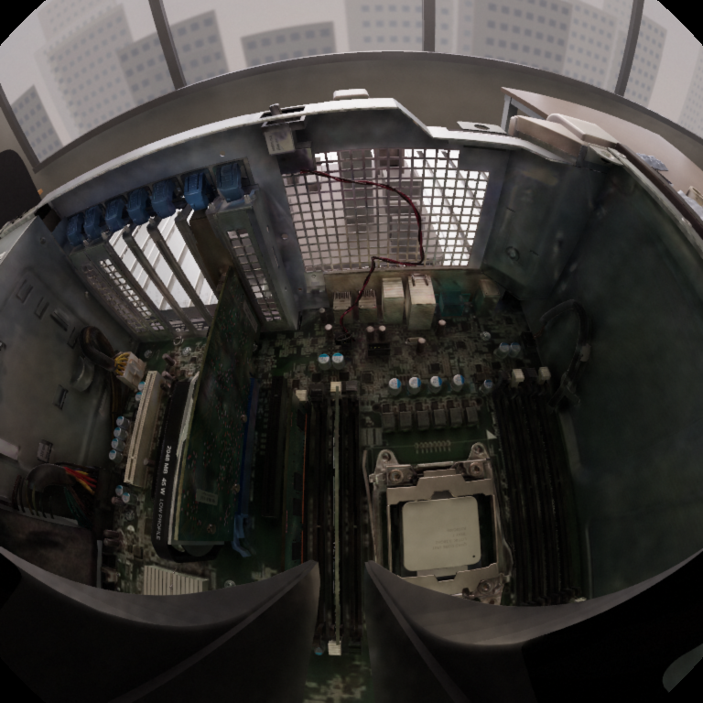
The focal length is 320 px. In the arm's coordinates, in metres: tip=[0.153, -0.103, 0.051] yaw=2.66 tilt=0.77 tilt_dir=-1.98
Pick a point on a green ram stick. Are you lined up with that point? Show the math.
Green ram stick: at (336, 501)
Spot straight below the gripper: (356, 551)
Gap right in the picture ≈ -0.008 m
Gap up in the picture ≈ 0.028 m
Picture right, in the arm's axes = (cos(yaw), sin(yaw)) = (cos(2.66), sin(2.66)) = (-0.886, 0.463)
Picture up, in the arm's axes = (-sin(yaw), cos(yaw)) = (-0.463, -0.886)
Move = gap right · picture right + gap up · picture up = -0.008 · (-0.886, 0.463) + 0.028 · (-0.463, -0.886) = (-0.006, -0.029) m
Goal = tip + move = (0.153, -0.103) + (-0.006, -0.029) = (0.147, -0.132) m
Distance to move = √((-0.006)² + (-0.029)²) = 0.030 m
Lined up (within 0.02 m)? 0.030 ≥ 0.02, so no
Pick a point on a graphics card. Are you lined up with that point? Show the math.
Graphics card: at (206, 478)
Spot straight below the gripper: (356, 551)
Gap right in the picture ≈ -0.067 m
Gap up in the picture ≈ 0.033 m
Picture right, in the arm's axes = (cos(yaw), sin(yaw)) = (cos(2.66), sin(2.66)) = (-0.886, 0.463)
Picture up, in the arm's axes = (-sin(yaw), cos(yaw)) = (-0.463, -0.886)
Move = gap right · picture right + gap up · picture up = -0.067 · (-0.886, 0.463) + 0.033 · (-0.463, -0.886) = (0.044, -0.060) m
Goal = tip + move = (0.153, -0.103) + (0.044, -0.060) = (0.197, -0.163) m
Distance to move = √(0.044² + (-0.060)²) = 0.074 m
Lined up (within 0.02 m)? 0.074 ≥ 0.02, so no
